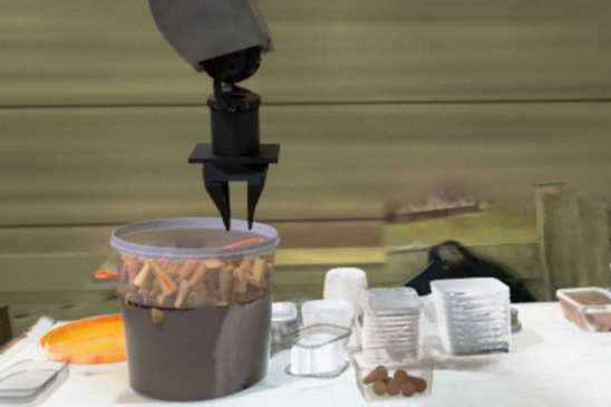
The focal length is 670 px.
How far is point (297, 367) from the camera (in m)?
0.83
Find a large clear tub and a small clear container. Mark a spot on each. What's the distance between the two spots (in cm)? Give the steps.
Large clear tub: pixel (232, 330), depth ≈ 76.4 cm
Small clear container: pixel (408, 369), depth ≈ 75.7 cm
Difference in the image plane ≈ 20.6 cm
Depth difference = 76.4 - 75.7 = 0.7 cm
Distance = √(difference in the image plane² + depth difference²) = √(20.6² + 0.7²) = 20.6 cm
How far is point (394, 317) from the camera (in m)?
0.88
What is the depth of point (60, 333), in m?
1.01
